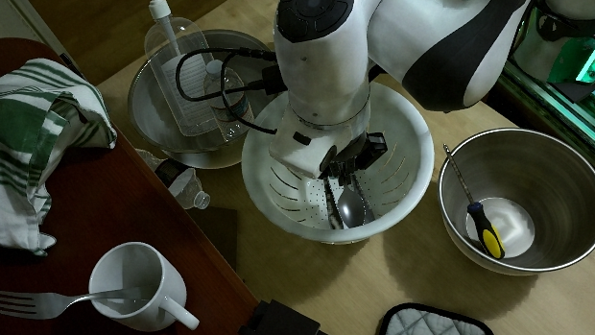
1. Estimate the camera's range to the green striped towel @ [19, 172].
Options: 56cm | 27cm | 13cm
56cm
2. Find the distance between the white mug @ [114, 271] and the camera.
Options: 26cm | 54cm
54cm
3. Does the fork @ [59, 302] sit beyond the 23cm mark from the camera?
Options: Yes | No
Yes
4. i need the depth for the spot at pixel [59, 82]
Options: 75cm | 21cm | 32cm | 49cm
75cm
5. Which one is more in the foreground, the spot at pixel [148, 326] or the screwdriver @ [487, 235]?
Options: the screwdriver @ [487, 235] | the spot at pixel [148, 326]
the spot at pixel [148, 326]
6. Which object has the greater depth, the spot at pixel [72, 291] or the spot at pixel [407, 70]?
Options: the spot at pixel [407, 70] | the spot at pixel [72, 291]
the spot at pixel [72, 291]
